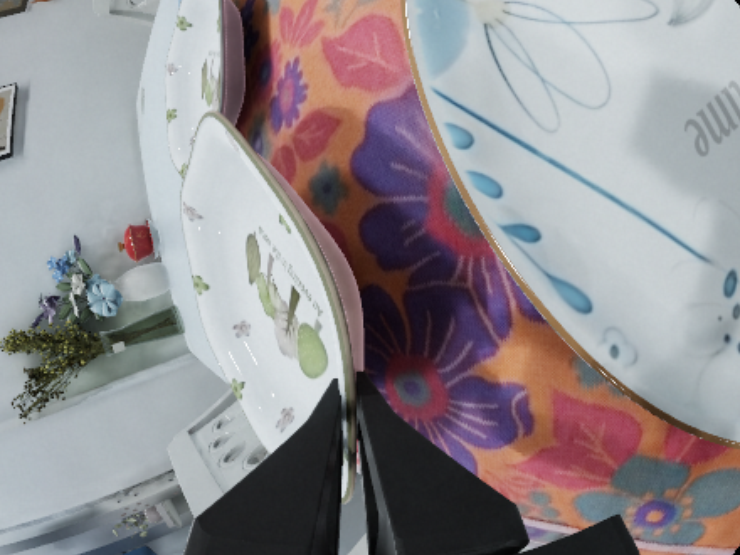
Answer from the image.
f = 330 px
Which is nearer in depth, the artificial flowers at (x=110, y=298) or the point at (x=609, y=441)?
Answer:
The point at (x=609, y=441)
Work out how far the red tea cup at (x=137, y=237) is from the white vase at (x=150, y=278). In cm, please.
Answer:
11.0 cm
Which is further into the scene, the dried yellow flowers at (x=79, y=347) or the white hexagonal plate at (x=249, y=300)?
Answer:
The dried yellow flowers
How far is the green glass vase at (x=145, y=330) from where the picture was taken? In cm, please.
Answer:
67.0 cm
So how far away from us is the red tea cup at (x=137, y=237) in this picture? In cm, please.
Answer:
66.7 cm
what depth is the white vase at (x=150, y=278) at
In cm, please.
Answer:
69.3 cm
How far back from the lens is the point at (x=644, y=274)? In cm, please.
Answer:
6.6 cm
